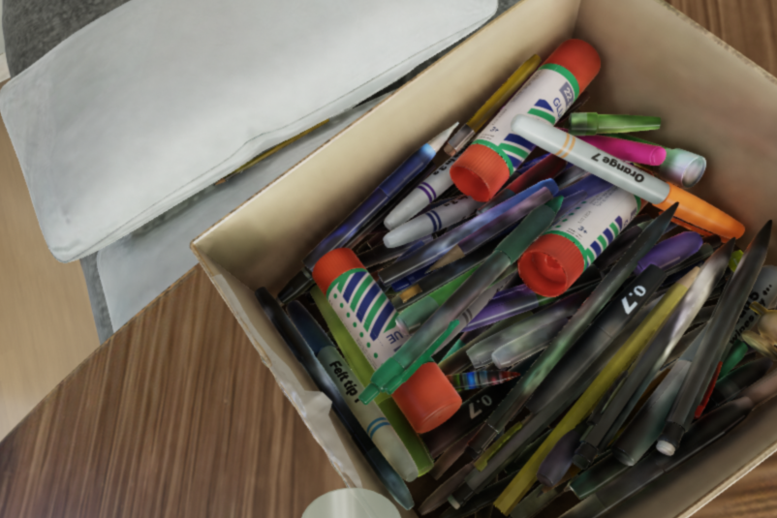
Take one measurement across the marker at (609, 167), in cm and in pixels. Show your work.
Actual span ≈ 8.7 cm
Edges: (512, 119), (666, 196)
Apparent span = √((666 - 512)² + (196 - 119)²) = 172 px
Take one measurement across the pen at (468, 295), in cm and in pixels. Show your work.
Actual span ≈ 13.6 cm
Edges: (363, 404), (562, 199)
Apparent span = √((562 - 363)² + (404 - 199)²) = 286 px
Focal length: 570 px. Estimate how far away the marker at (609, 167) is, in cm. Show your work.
Distance = focal length · actual span / apparent span = 570 · 8.7 / 172 = 28.8 cm
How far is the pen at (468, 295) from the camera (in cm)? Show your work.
Distance = focal length · actual span / apparent span = 570 · 13.6 / 286 = 27.1 cm
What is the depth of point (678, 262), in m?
0.266
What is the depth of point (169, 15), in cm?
76.4
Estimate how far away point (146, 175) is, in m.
0.692
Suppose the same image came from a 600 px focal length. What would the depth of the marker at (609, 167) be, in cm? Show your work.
Distance = focal length · actual span / apparent span = 600 · 8.7 / 172 = 30.3 cm
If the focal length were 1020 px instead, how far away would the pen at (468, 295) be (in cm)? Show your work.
Distance = focal length · actual span / apparent span = 1020 · 13.6 / 286 = 48.5 cm
